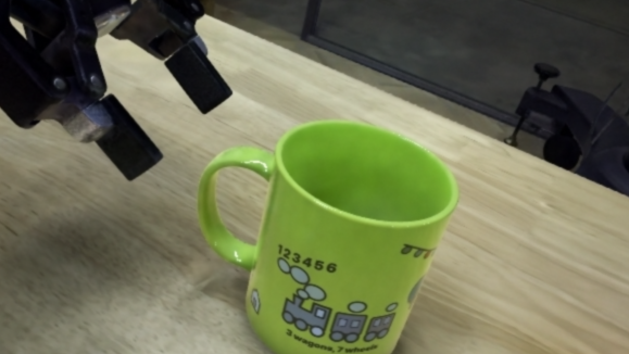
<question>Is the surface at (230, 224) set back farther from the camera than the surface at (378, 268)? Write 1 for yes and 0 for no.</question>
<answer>1</answer>
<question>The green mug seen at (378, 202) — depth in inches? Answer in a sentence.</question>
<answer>Seen from the camera, the green mug seen at (378, 202) lies at a depth of 13.3 in.</answer>
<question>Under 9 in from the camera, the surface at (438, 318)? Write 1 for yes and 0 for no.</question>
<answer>0</answer>
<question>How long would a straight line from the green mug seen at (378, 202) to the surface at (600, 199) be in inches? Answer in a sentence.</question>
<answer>A string stretched from the green mug seen at (378, 202) to the surface at (600, 199) would measure 10.0 in.</answer>
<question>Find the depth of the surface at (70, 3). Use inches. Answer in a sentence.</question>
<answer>From the viewpoint of this photo, the surface at (70, 3) is 10.2 in away.</answer>
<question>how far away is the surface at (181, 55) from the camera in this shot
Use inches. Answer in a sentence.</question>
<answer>The surface at (181, 55) sits 12.9 in from the camera.</answer>
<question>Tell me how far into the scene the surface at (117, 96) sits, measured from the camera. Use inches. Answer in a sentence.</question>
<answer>The surface at (117, 96) is at a depth of 19.0 in.</answer>
